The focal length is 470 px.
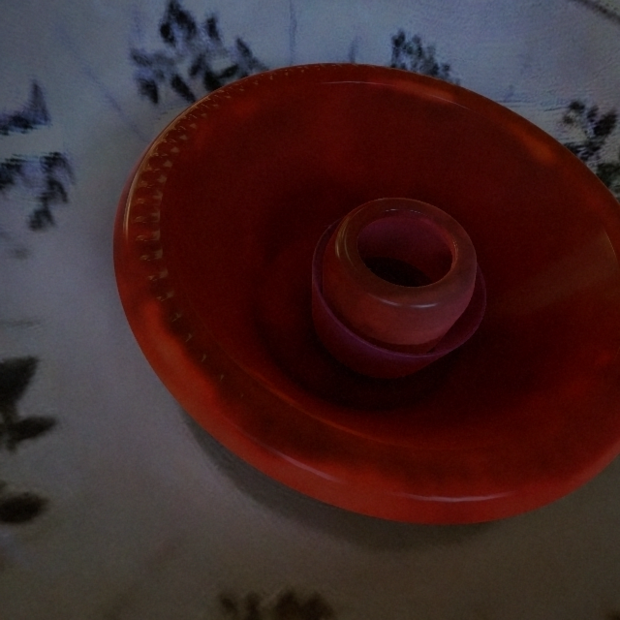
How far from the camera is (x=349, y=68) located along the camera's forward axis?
0.160 metres

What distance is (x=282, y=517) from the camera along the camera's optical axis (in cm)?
13.3

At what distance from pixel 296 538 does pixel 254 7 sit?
212mm

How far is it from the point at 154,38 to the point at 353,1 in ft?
0.300

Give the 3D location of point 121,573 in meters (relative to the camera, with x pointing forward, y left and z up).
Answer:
(0.115, 0.047, -0.065)

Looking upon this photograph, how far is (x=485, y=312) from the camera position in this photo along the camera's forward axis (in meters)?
0.166

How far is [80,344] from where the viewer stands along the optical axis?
0.147 metres

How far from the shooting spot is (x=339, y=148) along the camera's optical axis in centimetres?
17.1

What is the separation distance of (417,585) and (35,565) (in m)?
0.097

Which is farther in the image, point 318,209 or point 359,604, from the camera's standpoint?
point 318,209

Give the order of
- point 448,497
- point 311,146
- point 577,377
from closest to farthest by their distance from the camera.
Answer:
point 448,497, point 577,377, point 311,146

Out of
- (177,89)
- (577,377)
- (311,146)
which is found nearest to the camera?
(577,377)

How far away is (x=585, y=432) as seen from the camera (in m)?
0.103

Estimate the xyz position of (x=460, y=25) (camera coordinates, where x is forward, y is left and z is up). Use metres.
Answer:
(0.215, -0.070, 0.131)

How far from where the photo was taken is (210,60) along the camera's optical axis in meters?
0.204

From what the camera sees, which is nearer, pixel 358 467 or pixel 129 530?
pixel 358 467

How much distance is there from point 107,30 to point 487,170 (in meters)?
0.154

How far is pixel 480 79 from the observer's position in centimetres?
21.9

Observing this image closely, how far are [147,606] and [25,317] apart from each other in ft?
0.298

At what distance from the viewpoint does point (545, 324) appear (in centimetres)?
14.3

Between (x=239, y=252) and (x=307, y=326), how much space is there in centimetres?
3.5

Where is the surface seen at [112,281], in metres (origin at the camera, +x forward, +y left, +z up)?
(0.161, 0.068, 0.010)

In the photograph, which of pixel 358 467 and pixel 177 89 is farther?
pixel 177 89
